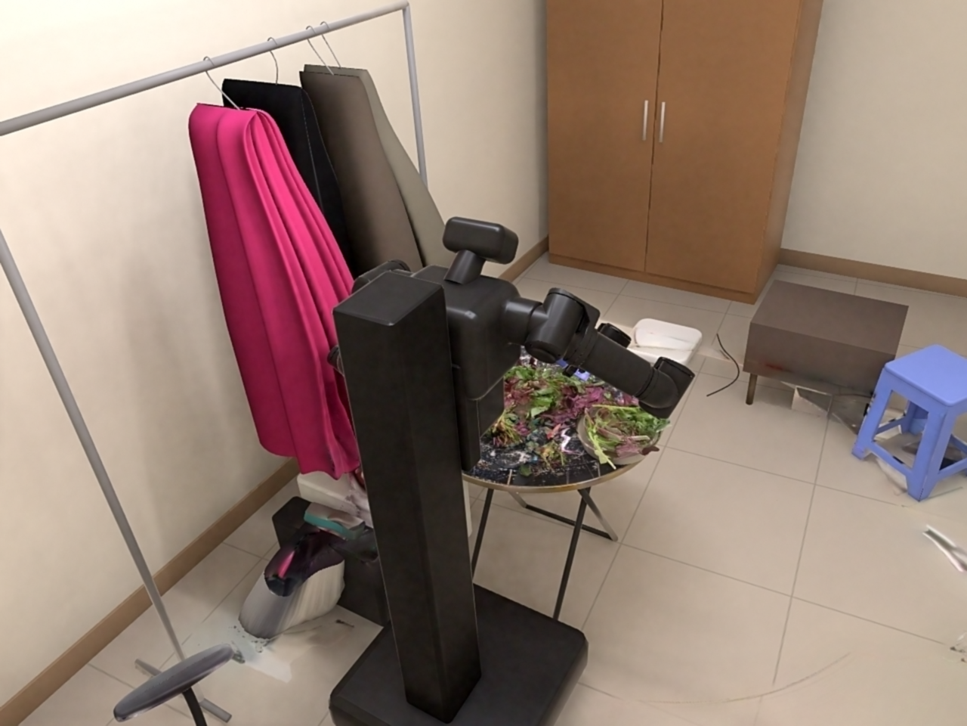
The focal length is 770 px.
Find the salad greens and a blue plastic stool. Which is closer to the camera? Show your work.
Salad greens: at (620, 433), depth ≈ 212.8 cm
Blue plastic stool: at (925, 371), depth ≈ 287.8 cm
Comparison: 212.8 < 287.8
Closer to the camera: salad greens
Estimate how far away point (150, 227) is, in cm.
237.3
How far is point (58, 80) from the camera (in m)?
2.023
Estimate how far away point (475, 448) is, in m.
1.742
